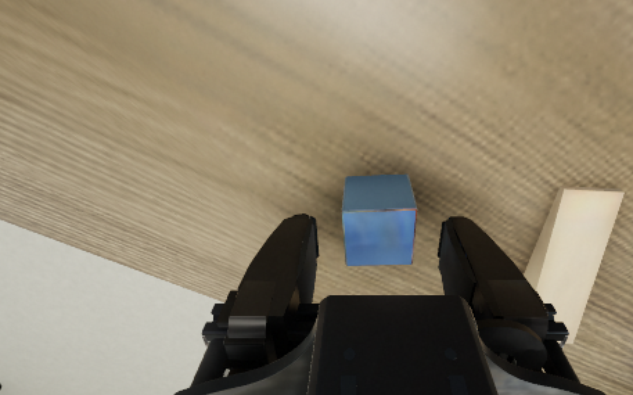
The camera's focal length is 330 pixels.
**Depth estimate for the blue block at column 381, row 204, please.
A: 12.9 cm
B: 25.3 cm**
A

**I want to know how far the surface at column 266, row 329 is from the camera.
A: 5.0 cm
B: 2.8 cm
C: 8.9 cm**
C

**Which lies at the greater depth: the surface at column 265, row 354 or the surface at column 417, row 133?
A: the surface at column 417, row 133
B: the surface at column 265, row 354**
A

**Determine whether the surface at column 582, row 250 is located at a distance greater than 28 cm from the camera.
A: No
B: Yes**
A

